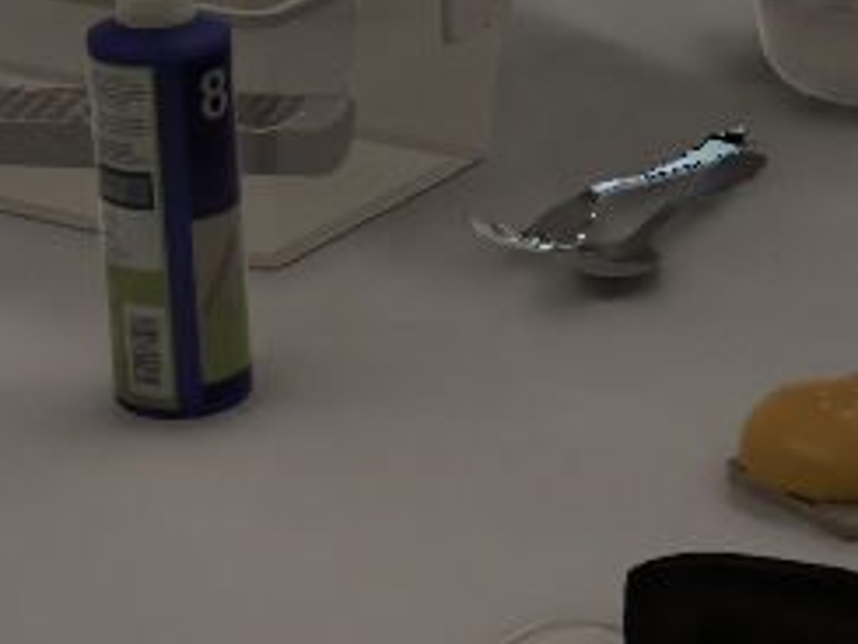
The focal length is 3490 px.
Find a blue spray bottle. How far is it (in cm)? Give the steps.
Location: (162, 341)
Edges: (158, 28), (186, 419)
Apparent size = sqrt((186 - 158)^2 + (419 - 28)^2) = 392 px
Actual size: about 14.1 cm
Distance = focal length * actual size / apparent size = 3490 * 14.1 / 392 = 125.5 cm
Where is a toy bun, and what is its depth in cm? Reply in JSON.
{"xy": [793, 439], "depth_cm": 112.7}
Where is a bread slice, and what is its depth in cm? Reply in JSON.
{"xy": [852, 519], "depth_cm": 110.9}
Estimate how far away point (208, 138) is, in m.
1.201
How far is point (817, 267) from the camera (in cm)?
133.8
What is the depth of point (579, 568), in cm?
110.0
